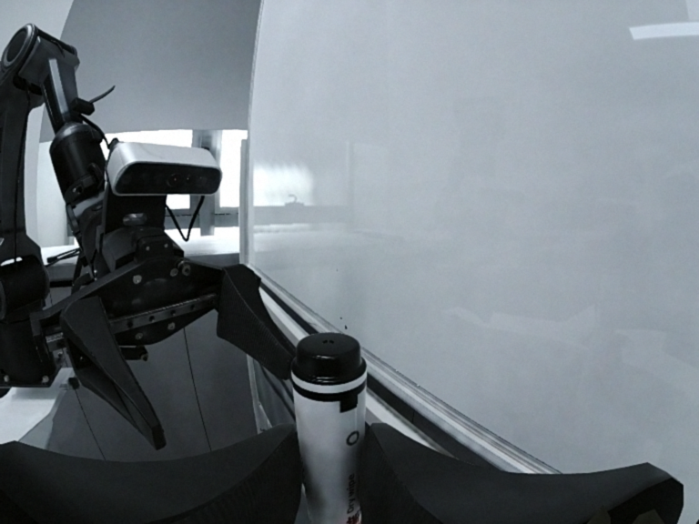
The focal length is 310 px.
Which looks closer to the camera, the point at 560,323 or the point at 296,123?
the point at 560,323

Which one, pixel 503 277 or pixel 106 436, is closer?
pixel 503 277

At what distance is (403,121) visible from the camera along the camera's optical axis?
0.20m

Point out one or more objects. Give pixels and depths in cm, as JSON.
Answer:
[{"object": "white marker", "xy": [342, 402], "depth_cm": 5.4}]

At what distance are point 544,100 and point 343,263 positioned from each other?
222 millimetres

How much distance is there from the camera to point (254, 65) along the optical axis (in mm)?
635

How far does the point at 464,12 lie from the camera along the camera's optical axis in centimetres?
13.6

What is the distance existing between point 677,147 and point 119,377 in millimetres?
236

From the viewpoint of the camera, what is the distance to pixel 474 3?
0.13 metres

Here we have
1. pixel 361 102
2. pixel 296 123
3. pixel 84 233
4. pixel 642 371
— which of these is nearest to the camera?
pixel 642 371

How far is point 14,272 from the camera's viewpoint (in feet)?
0.69

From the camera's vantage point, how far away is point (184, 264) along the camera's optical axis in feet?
0.53

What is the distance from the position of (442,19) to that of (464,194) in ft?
0.40

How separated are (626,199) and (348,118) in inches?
9.42

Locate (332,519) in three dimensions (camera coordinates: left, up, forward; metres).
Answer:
(0.004, -0.066, 0.059)

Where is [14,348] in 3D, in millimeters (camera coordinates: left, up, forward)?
(408, -106, 203)

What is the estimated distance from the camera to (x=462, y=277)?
0.554 ft

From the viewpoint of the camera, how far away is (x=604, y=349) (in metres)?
0.10
